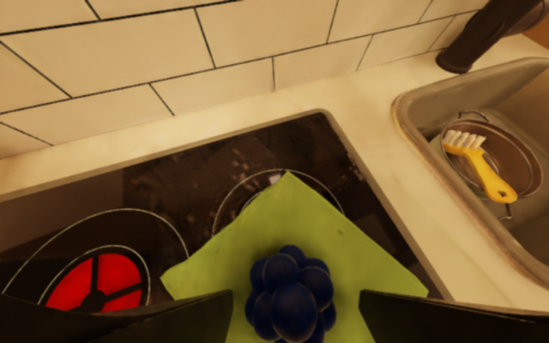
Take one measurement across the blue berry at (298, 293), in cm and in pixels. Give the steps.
Real span ~ 4.1 cm
Opposite edges: (249, 293), (333, 293)
Apparent span = 333 - 249 = 84 px
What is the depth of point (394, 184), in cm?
12.9
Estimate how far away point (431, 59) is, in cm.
19.5
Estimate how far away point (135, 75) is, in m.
0.115
